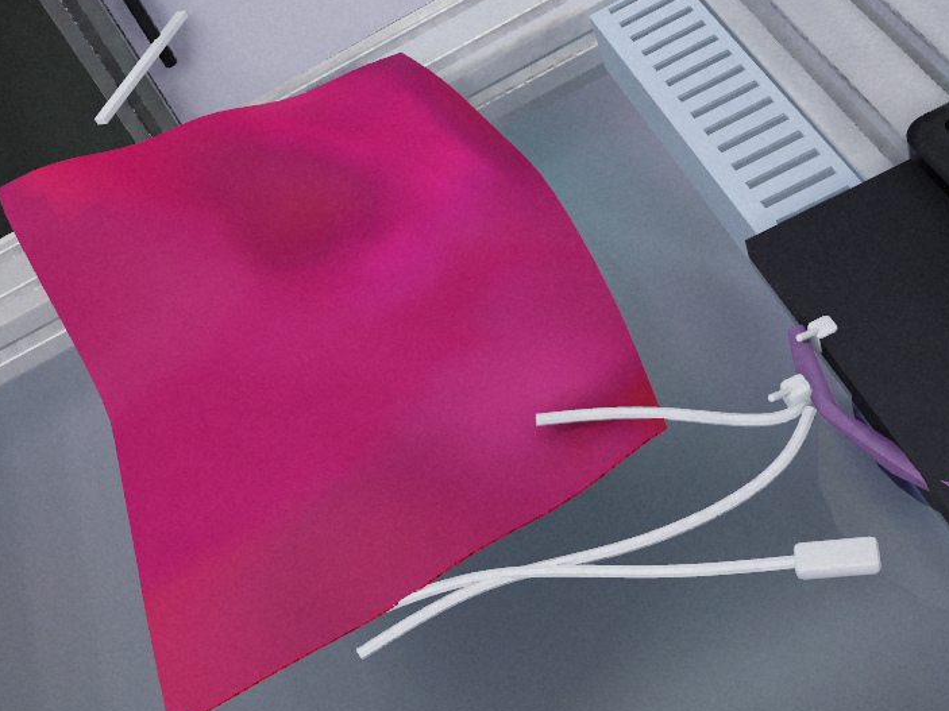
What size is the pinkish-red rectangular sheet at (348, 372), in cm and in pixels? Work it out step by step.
Actual size ≈ 18.4 cm
Edges: (116, 447), (608, 289)
Size in the image = √((608 - 116)² + (447 - 289)²) = 517 px
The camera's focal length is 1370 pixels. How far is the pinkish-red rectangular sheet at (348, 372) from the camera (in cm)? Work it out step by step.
Depth = focal length · actual size / size in the image = 1370 · 18.4 / 517 = 48.8 cm
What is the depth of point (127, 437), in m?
0.50
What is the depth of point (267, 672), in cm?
42.1
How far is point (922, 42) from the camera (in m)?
0.49
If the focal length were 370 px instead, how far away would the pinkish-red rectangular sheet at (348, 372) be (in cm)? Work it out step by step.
Depth = focal length · actual size / size in the image = 370 · 18.4 / 517 = 13.2 cm
